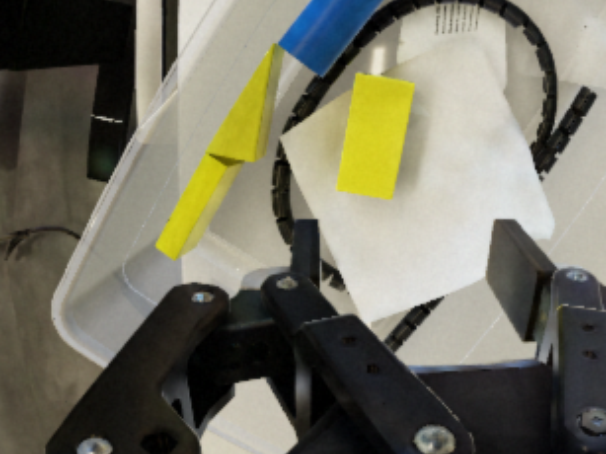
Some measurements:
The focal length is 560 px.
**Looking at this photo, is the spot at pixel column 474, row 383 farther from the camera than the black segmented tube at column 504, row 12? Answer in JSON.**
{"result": false}

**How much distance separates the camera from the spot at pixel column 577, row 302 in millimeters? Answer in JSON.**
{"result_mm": 110}

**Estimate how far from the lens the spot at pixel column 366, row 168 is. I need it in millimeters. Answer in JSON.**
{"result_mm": 275}

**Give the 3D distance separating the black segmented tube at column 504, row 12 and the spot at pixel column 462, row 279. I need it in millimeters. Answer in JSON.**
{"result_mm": 145}

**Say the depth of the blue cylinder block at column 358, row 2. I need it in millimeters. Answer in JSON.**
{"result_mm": 248}

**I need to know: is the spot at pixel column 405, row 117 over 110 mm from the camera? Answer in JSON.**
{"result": true}

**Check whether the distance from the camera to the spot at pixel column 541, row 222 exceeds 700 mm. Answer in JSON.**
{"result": false}

